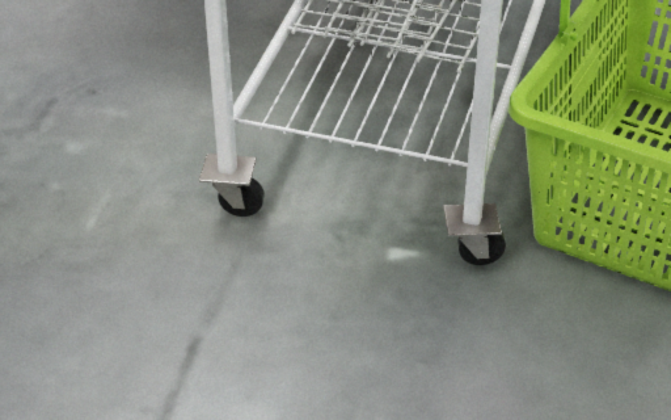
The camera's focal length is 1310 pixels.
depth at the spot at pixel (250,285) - 1.27 m.
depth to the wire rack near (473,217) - 1.24 m.
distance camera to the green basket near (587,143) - 1.15 m.
